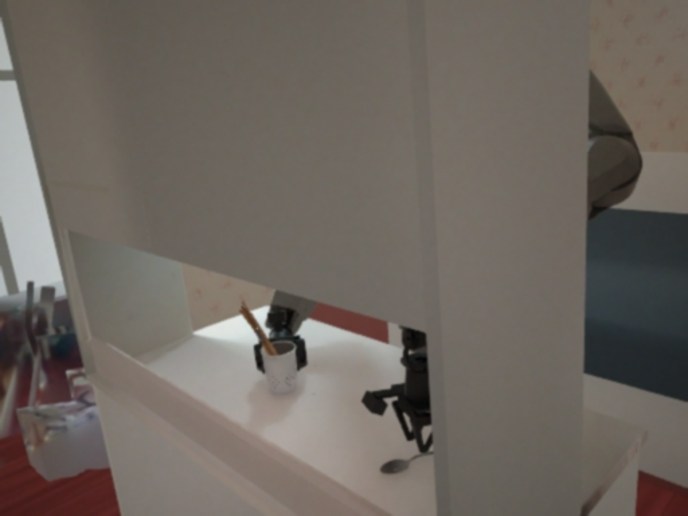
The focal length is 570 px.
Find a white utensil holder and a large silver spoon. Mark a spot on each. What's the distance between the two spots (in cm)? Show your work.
White utensil holder: pixel (278, 372), depth: about 129.0 cm
Large silver spoon: pixel (387, 466), depth: about 102.2 cm
Gap in the image plane: about 25.3 cm
Depth gap = 129.0 - 102.2 = 26.8 cm
Distance = sqrt(gap in the image plane^2 + depth gap^2) = sqrt(25.3^2 + 26.8^2) = 36.9 cm
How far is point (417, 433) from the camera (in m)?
0.977
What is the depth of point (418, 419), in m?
0.964
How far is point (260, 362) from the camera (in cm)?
137.1
